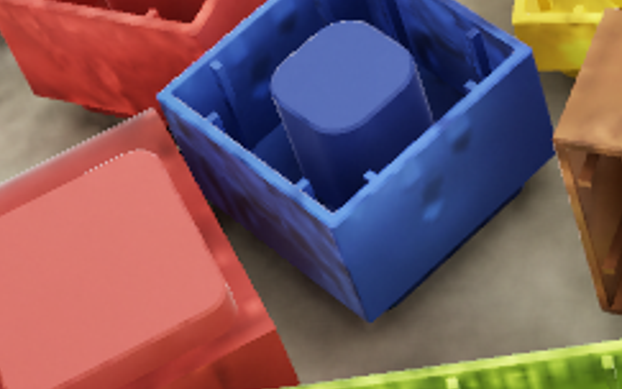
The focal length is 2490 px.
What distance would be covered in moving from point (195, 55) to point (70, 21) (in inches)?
0.69

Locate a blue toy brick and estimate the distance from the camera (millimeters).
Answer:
(369,98), 283 millimeters

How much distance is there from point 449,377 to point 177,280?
0.113 feet

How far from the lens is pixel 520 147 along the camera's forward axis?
28.9 centimetres

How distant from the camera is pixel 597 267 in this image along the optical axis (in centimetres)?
27.8

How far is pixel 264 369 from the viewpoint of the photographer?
0.276 m

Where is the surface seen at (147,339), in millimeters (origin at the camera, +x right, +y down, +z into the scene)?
(-18, 16, 269)

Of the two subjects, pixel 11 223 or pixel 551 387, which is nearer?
pixel 551 387

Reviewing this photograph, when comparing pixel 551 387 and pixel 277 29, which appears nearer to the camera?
pixel 551 387

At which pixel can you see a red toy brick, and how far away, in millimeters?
[98,374], 269 millimeters

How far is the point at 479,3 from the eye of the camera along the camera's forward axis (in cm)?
31.9

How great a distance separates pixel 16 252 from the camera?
281mm

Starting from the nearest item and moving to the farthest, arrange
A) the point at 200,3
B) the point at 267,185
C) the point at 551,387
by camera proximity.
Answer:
the point at 551,387 < the point at 267,185 < the point at 200,3

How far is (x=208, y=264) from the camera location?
27.3 cm

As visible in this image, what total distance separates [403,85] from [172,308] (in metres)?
0.038

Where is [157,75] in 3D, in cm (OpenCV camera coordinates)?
(-1.9, -1.5, 30.4)

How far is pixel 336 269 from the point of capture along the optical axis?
282mm

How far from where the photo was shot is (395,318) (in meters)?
0.293

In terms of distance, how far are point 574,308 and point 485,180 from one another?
0.059ft
